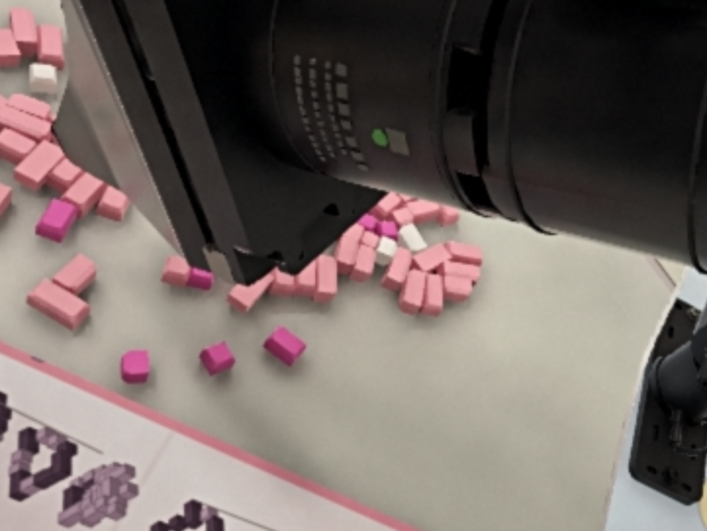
Could you figure out which of the spot at x=480, y=261 and the spot at x=378, y=32 is farther away? Answer in a sentence.

The spot at x=480, y=261 is the more distant one.

Find the real distance, not the image one, between the spot at x=686, y=241 and the spot at x=429, y=165. Answer in a sentence.

They're about 0.048m apart.

Tell me the distance from the viewpoint to the spot at x=429, y=165. Tell me briefly.

0.153m.

So how far away from us is the spot at x=155, y=500 in this picture? Tell me briefly.

About 0.284m from the camera.

